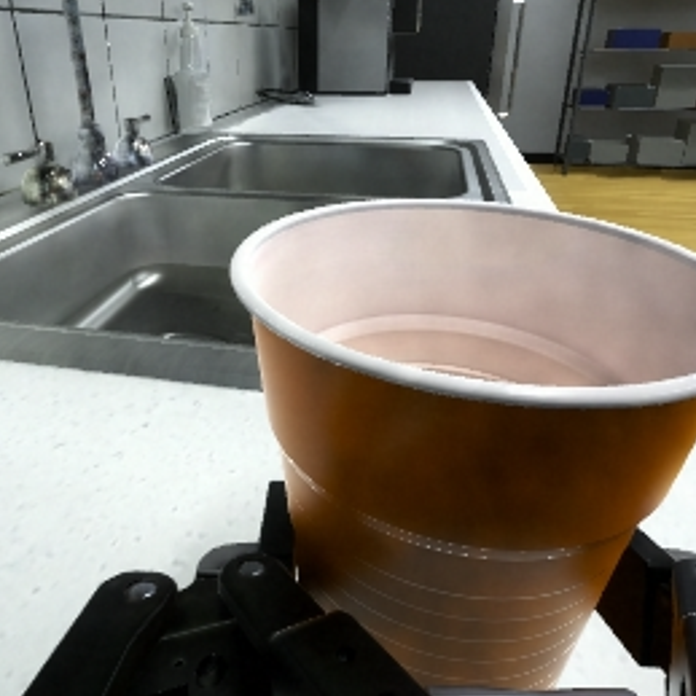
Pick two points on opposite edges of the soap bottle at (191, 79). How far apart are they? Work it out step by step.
Actual size ≈ 22.7 cm
Opposite edges: (185, 3), (196, 133)
Apparent size = √((196 - 185)² + (133 - 3)²) = 130 px
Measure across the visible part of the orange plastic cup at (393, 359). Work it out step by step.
Actual size ≈ 7.8 cm
Opposite edges: (234, 255), (640, 521)
Apparent size = √((640 - 234)² + (521 - 255)²) = 485 px
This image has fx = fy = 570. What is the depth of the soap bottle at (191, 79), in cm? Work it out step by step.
Depth = focal length × actual size / apparent size = 570 × 22.7 / 130 = 99.5 cm
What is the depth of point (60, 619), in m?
0.180
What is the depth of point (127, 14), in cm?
91.3
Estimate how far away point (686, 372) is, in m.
0.108
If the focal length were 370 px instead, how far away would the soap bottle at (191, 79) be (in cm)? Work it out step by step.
Depth = focal length × actual size / apparent size = 370 × 22.7 / 130 = 64.6 cm
